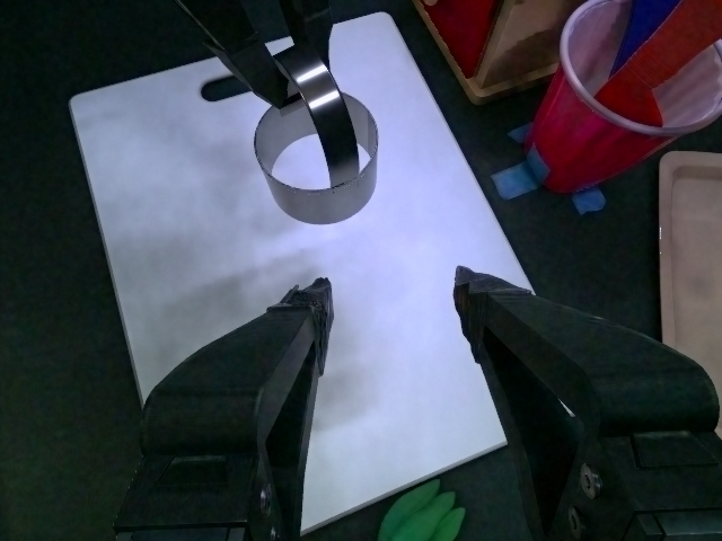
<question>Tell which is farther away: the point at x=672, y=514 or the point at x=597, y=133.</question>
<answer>The point at x=597, y=133.</answer>
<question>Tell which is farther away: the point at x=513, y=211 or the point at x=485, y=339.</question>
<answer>The point at x=513, y=211.</answer>
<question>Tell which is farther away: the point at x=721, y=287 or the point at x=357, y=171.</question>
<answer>The point at x=721, y=287.</answer>
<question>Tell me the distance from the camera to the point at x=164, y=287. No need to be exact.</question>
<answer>Approx. 33 centimeters.</answer>
